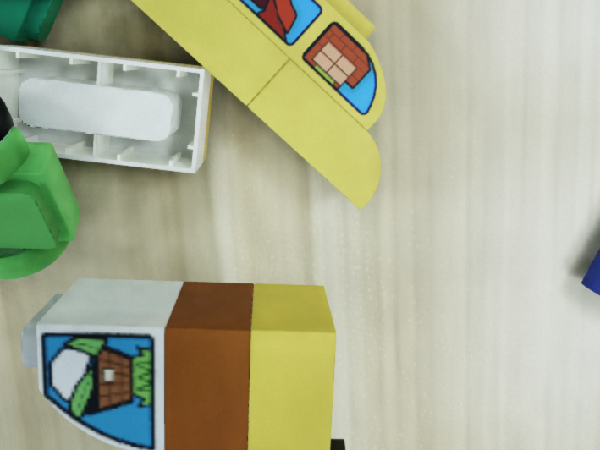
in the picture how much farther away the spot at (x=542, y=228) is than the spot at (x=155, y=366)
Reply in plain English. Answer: The spot at (x=542, y=228) is 9.2 cm farther back.
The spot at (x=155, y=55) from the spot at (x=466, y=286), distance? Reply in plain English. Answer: Roughly 14.1 cm.
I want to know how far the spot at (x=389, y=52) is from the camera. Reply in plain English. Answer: The camera is 21.4 cm from the spot at (x=389, y=52).
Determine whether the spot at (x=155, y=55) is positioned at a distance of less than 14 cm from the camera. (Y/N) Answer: N.
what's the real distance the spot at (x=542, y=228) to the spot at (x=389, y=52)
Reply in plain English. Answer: Somewhere around 8.6 cm.
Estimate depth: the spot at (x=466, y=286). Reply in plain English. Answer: The spot at (x=466, y=286) sits about 23.8 cm away.
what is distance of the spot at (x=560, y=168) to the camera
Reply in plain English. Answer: It's about 22.7 cm away.
